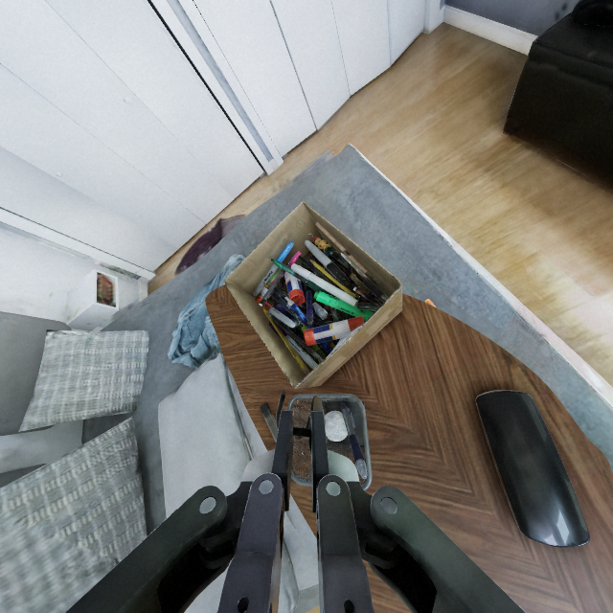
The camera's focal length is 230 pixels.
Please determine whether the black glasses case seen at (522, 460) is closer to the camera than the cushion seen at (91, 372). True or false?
True.

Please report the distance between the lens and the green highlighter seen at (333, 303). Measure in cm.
Approximately 37.7cm.

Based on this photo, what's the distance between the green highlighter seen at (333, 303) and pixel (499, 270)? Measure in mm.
Approximately 1251mm.

